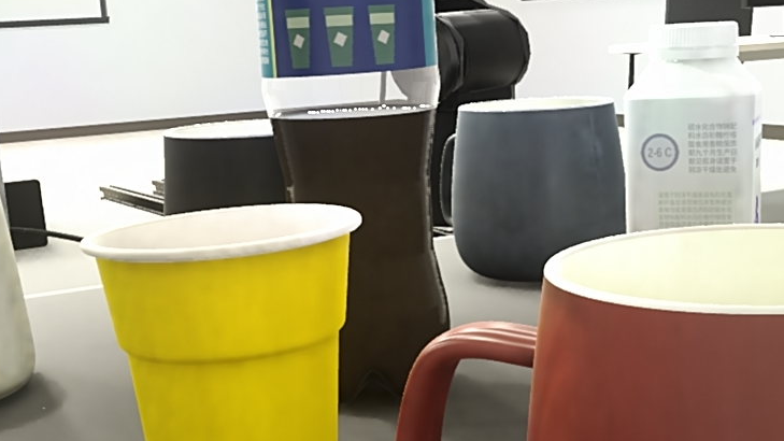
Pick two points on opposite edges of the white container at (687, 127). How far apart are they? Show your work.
Actual span ~ 6.0 cm
Edges: (625, 128), (761, 126)
Span in pixels = sqrt((761 - 625)**2 + (128 - 126)**2) = 136 px
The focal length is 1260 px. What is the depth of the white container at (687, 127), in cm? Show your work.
Distance = focal length * actual span / span in pixels = 1260 * 6.0 / 136 = 55.6 cm
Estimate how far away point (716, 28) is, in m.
0.528
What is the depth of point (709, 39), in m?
0.528
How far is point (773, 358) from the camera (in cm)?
19.4
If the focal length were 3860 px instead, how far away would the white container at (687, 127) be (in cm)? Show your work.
Distance = focal length * actual span / span in pixels = 3860 * 6.0 / 136 = 170.3 cm
